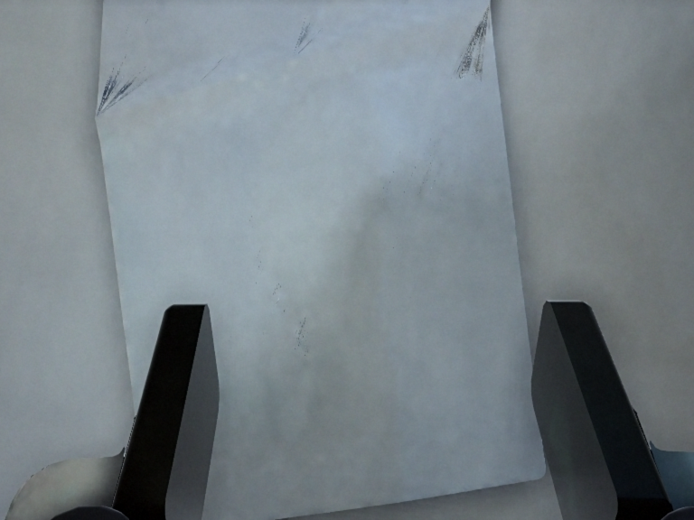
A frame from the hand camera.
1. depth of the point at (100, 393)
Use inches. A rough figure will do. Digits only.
6
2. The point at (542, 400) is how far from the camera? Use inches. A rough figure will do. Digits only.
5
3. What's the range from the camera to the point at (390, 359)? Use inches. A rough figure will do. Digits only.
6
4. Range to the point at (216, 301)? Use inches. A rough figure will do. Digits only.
6
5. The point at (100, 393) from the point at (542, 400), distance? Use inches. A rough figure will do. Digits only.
4
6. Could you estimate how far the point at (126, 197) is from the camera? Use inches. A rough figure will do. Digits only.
6
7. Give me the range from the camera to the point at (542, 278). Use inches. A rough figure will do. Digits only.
6
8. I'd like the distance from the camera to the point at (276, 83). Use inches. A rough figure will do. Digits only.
6
